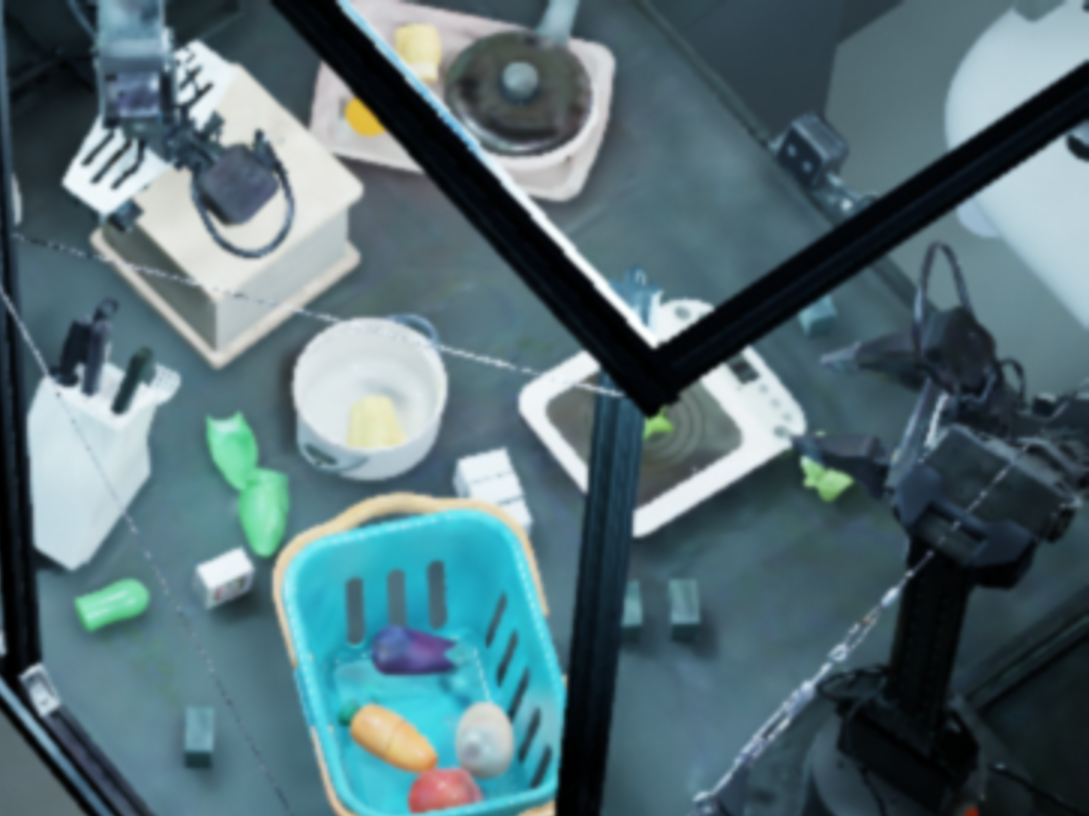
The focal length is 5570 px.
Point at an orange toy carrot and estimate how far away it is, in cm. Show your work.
Position in the image: (373, 733)
Opposite edges: (342, 709), (434, 764)
Apparent size = √((434 − 342)² + (764 − 709)²) = 107 px
True size ≈ 8.1 cm
Depth = focal length × true size ÷ apparent size = 5570 × 8.1 ÷ 107 = 421.7 cm
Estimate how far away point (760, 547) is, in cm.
415.6
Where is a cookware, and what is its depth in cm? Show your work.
Position in the image: (505, 94)
Opposite edges: (471, 43), (569, 142)
Apparent size = √((569 − 471)² + (142 − 43)²) = 139 px
True size ≈ 11.3 cm
Depth = focal length × true size ÷ apparent size = 5570 × 11.3 ÷ 139 = 452.8 cm
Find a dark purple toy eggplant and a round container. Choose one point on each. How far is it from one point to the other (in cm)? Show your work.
Dark purple toy eggplant: pixel (412, 649), depth ≈ 406.7 cm
Round container: pixel (331, 367), depth ≈ 421.6 cm
Difference in the image plane ≈ 21.6 cm
Depth difference = 421.6 − 406.7 = 14.9 cm
Total distance = √(difference in the image plane² + depth difference²) = √(21.6² + 14.9²) = 26.2 cm
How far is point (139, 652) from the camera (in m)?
4.104
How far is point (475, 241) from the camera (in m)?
4.284
